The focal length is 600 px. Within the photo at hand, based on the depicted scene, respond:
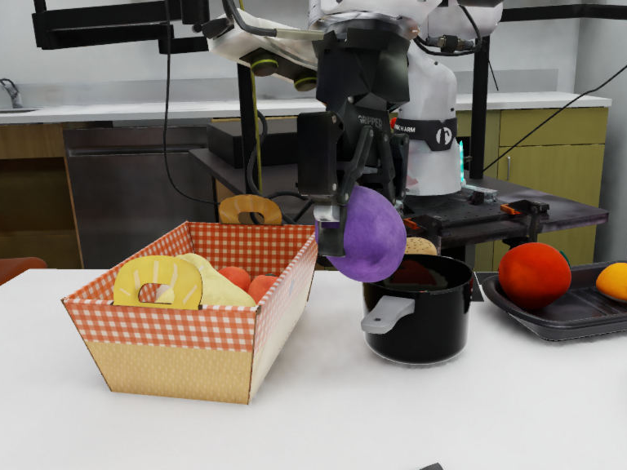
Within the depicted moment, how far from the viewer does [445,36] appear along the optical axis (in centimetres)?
77.8

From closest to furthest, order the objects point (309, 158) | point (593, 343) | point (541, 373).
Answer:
1. point (309, 158)
2. point (541, 373)
3. point (593, 343)

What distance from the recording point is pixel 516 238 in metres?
1.09

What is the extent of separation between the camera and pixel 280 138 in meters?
1.67

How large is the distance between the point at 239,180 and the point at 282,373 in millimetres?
962

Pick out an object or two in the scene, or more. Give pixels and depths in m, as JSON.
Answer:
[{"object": "red checkered basket", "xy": [204, 339], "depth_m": 0.506}, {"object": "black saucepan", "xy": [385, 323], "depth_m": 0.503}, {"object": "yellow cord", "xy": [259, 161], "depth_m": 1.154}, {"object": "purple fruit", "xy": [366, 234], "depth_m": 0.442}, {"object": "large red plush tomato", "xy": [546, 278], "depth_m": 0.647}]

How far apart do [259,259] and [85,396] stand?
26.2 centimetres

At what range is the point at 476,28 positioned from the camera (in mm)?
890

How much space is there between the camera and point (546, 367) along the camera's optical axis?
1.880 ft

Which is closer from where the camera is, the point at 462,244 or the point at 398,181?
the point at 398,181

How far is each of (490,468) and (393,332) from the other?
0.547 feet

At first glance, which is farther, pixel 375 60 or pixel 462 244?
pixel 462 244

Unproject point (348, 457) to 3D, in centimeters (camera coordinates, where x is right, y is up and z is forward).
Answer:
(2.7, -17.0, 45.7)

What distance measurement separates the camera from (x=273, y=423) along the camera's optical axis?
19.85 inches

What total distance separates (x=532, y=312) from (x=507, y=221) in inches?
16.70

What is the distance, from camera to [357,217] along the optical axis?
1.459ft

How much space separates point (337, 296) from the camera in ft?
2.51

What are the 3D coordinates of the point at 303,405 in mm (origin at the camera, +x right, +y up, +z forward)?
(-9, -150, 528)
